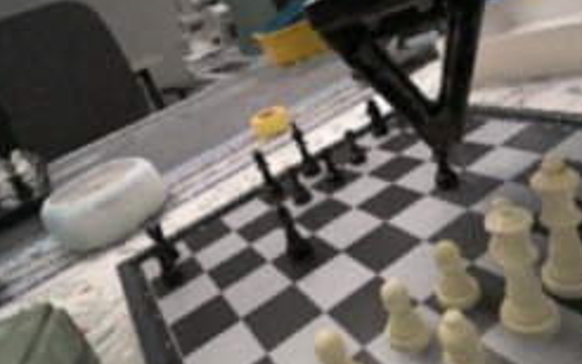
How much farther point (13, 74) is than point (415, 24) from the camera: 152 cm.
Point (524, 334) appears at a camera distance of 14 cm.
Point (17, 343) and point (43, 24) are 184 cm apart.
Along the camera's viewing axis, point (17, 343) is 21 cm out.
A string stretched from point (13, 74) to point (415, 24) would measure 185 cm.
